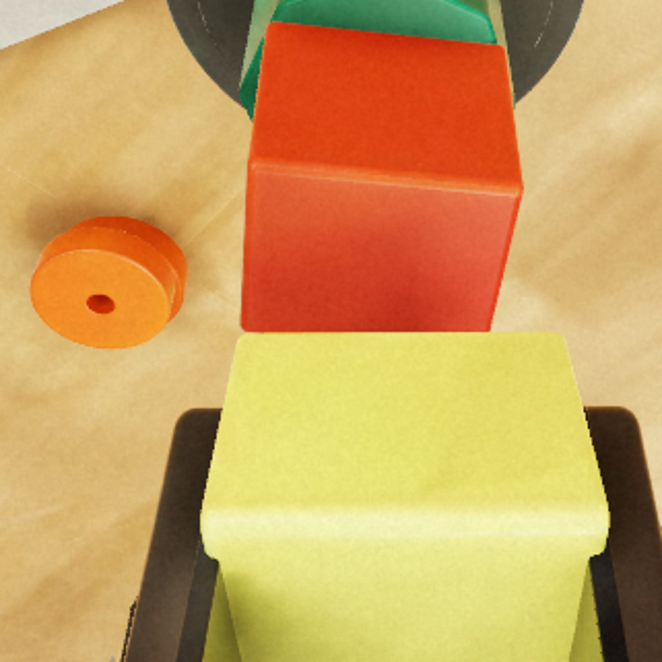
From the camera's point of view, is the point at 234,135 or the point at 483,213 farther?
the point at 234,135

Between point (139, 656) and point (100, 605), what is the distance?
1.202 feet

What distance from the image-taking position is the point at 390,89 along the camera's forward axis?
13.8 cm

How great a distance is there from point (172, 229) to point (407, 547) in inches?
8.70

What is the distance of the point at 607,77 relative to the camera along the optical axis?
26.3cm

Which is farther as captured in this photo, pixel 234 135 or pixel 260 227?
pixel 234 135

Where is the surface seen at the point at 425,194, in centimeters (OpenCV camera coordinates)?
(1.1, -1.6, 12.8)

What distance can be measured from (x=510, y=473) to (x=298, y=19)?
0.261 ft

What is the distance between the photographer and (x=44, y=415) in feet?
1.179

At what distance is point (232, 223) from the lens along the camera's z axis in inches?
11.83

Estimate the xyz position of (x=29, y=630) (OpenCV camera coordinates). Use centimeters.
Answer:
(-11.9, 11.9, 45.3)

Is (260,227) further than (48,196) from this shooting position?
No

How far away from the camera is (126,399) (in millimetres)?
353

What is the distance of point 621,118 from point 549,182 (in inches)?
1.02

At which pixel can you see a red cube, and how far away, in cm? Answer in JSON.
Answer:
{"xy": [413, 188], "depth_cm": 12.7}

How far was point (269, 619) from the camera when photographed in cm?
10.1

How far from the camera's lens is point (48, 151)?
0.939 feet

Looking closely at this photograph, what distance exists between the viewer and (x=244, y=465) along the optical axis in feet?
0.317
